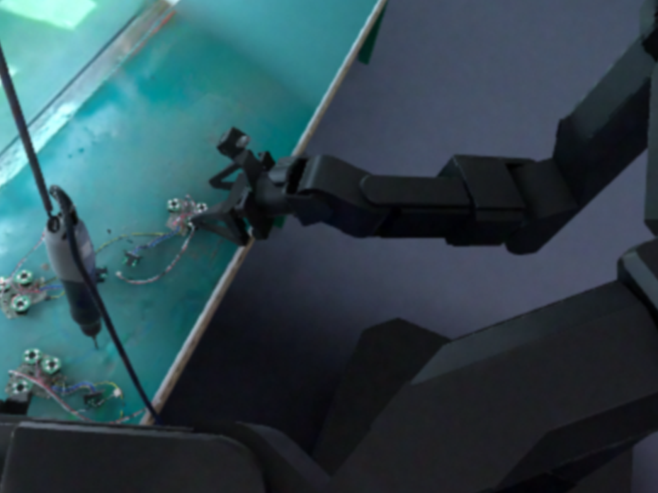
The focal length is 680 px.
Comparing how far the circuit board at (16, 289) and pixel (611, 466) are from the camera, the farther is pixel (611, 466).
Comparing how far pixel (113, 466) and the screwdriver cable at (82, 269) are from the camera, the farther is the screwdriver cable at (82, 269).
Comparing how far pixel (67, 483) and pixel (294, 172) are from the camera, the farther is pixel (294, 172).
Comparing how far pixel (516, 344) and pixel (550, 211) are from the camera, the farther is pixel (550, 211).
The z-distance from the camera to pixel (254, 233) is 85.2 centimeters.
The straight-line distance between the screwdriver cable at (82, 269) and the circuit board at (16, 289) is 30.9 centimeters.
